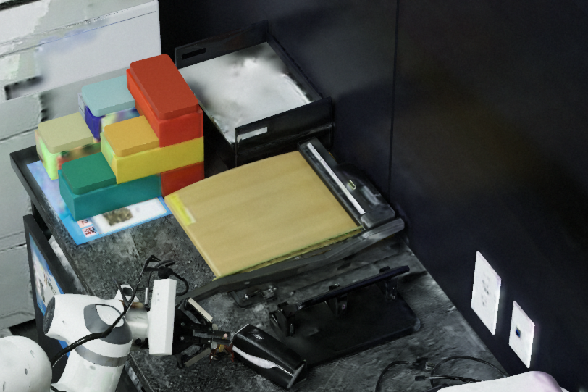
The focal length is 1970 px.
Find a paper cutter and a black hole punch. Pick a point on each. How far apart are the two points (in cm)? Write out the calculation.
Paper cutter: at (285, 238), depth ≈ 392.2 cm
Black hole punch: at (386, 316), depth ≈ 381.2 cm
Offset across the image ≈ 24.4 cm
Depth offset = 392.2 - 381.2 = 11.0 cm
Total distance = sqrt(offset across the image^2 + depth offset^2) = sqrt(24.4^2 + 11.0^2) = 26.8 cm
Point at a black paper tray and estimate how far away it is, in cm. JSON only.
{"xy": [285, 139], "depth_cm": 410.5}
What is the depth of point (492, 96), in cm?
341.4
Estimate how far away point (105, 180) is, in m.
4.009
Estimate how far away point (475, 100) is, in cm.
347.9
